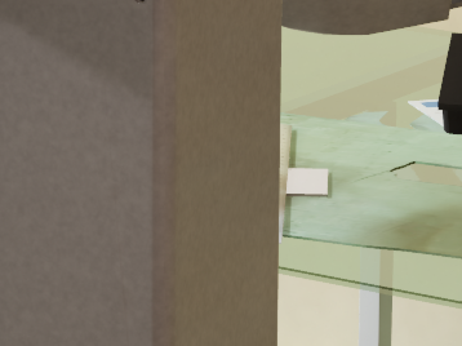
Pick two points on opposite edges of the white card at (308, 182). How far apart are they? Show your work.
True size: about 2.8 cm
Endpoints: (287, 181), (327, 183)
Size in the image = sqrt((327 - 287)^2 + (183 - 181)^2) = 40 px
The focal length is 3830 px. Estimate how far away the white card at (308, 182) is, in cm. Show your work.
Distance from the camera = focal length * true size / size in the image = 3830 * 2.8 / 40 = 268.1 cm
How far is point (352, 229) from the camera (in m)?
2.56
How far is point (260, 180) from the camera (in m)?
2.15
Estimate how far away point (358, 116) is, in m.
2.86
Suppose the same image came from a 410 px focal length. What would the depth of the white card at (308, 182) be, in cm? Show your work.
Distance from the camera = focal length * true size / size in the image = 410 * 2.8 / 40 = 28.7 cm
